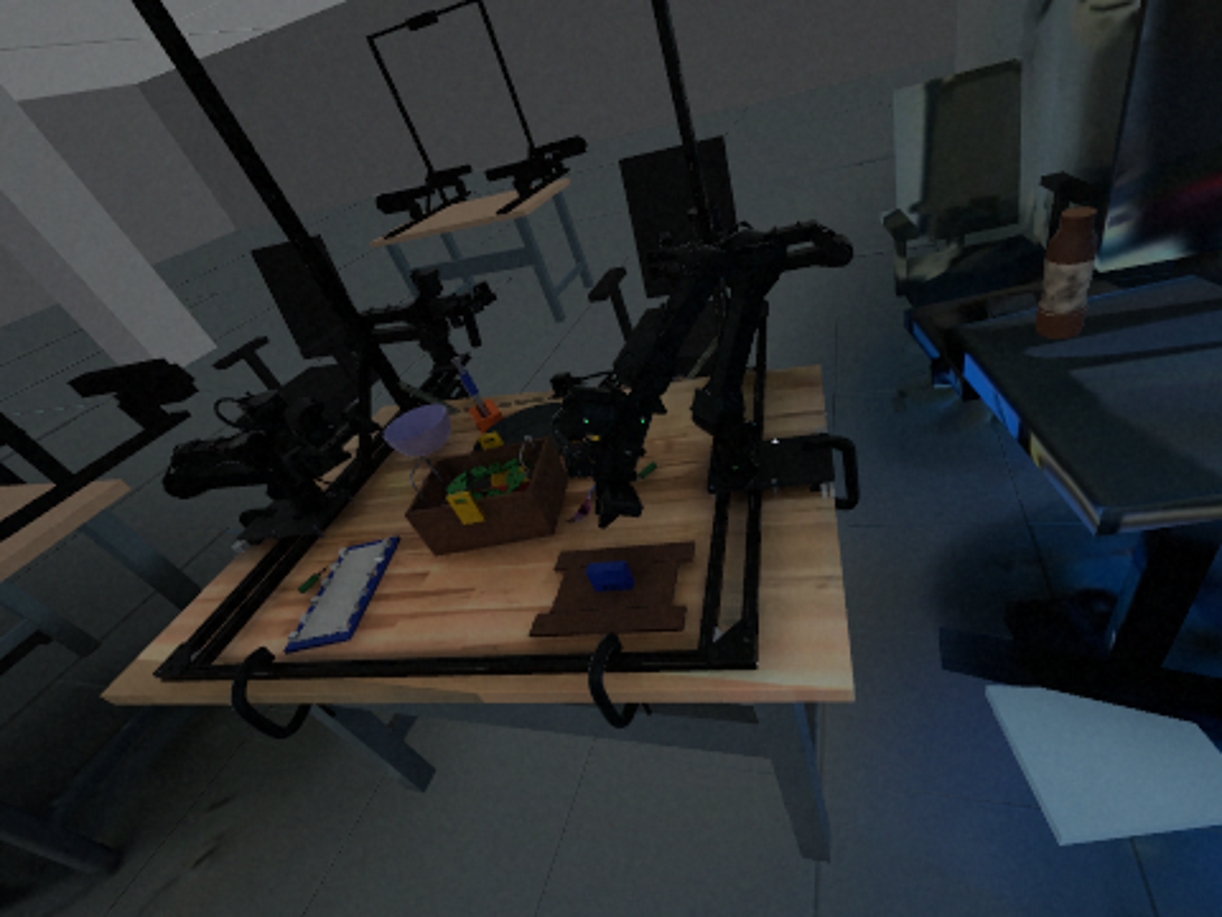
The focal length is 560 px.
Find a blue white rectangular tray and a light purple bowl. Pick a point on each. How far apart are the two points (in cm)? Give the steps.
Blue white rectangular tray: at (352, 566), depth ≈ 103.8 cm
Light purple bowl: at (421, 429), depth ≈ 137.8 cm
Offset across the image ≈ 27.5 cm
Depth offset = 137.8 − 103.8 = 34.0 cm
Straight-line distance = √(offset across the image² + depth offset²) = √(27.5² + 34.0²) = 43.7 cm
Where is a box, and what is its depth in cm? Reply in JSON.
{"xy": [454, 536], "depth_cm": 99.0}
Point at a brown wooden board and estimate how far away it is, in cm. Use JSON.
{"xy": [594, 599], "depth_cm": 83.4}
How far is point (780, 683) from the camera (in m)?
0.68
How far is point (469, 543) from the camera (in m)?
1.00
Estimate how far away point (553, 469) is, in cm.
104.3
